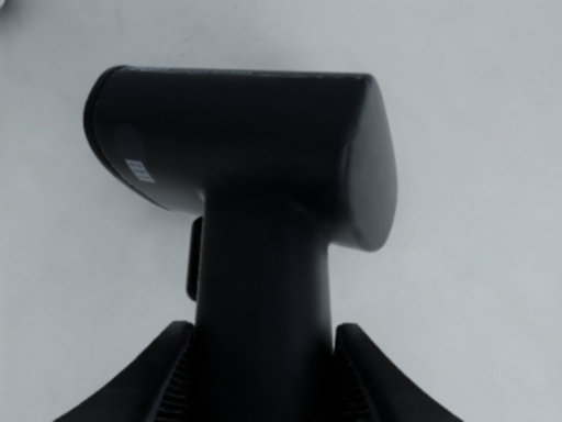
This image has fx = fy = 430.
**Question:** Need to know if pixel <215, 256> is further from the camera than pixel <553, 195>.
**Answer:** no

**Question:** What's the camera's distance to the black barcode scanner located at <253, 146>?
**Answer:** approximately 4.4in

**Question:** Length of the straight line joining the black barcode scanner located at <253, 146> and pixel <14, 152>?
**Answer:** approximately 6.4in

